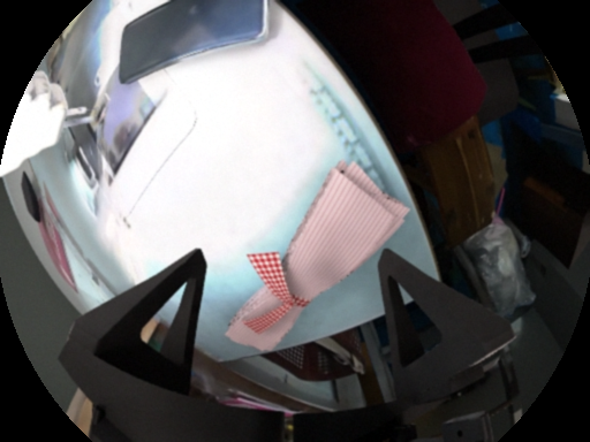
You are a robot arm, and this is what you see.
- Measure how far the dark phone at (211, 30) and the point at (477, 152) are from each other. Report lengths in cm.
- approx. 63.5 centimeters
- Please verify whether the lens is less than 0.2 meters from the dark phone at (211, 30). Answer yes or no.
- yes
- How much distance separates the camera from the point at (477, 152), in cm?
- approx. 38.8 centimeters
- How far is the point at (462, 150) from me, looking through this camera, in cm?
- approx. 39.4 centimeters
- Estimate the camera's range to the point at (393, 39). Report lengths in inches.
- approx. 11.2 inches
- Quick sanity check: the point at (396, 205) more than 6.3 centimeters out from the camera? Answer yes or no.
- yes
